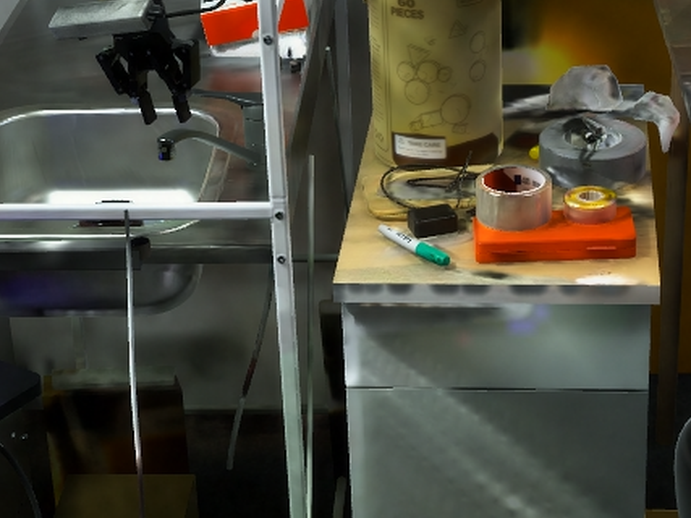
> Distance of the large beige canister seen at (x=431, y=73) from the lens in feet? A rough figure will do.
9 ft
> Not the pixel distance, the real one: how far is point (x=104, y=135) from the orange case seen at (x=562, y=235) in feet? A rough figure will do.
3 ft
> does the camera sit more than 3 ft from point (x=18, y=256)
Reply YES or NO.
YES
